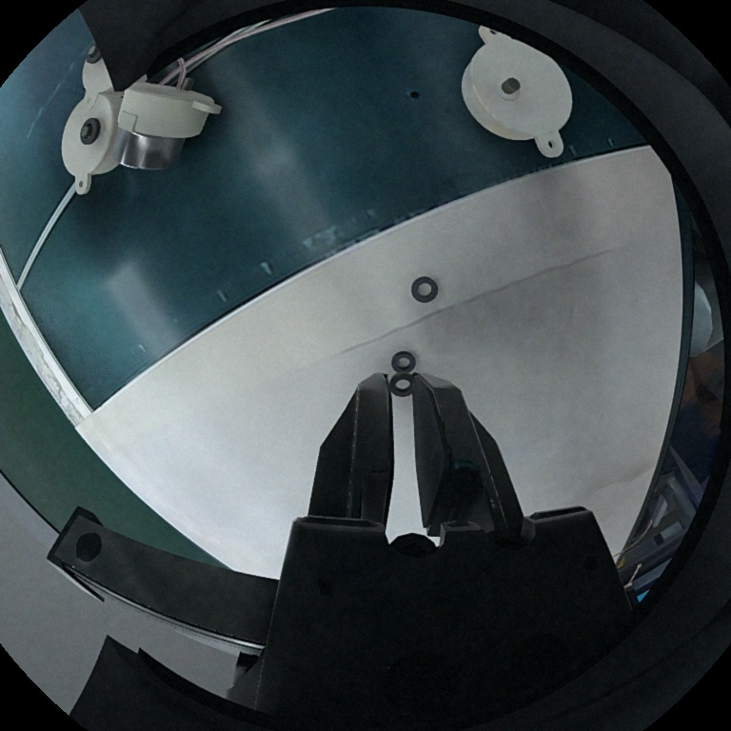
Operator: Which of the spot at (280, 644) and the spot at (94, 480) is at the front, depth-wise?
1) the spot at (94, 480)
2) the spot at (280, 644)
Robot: 2
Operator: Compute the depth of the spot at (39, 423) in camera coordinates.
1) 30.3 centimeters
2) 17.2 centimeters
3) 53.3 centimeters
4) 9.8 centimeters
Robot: 2
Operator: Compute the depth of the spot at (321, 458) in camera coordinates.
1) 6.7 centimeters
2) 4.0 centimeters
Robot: 1
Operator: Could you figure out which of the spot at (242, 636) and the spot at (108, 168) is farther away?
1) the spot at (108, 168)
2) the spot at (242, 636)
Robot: 1
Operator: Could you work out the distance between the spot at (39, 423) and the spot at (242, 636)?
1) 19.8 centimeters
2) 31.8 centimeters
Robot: 2
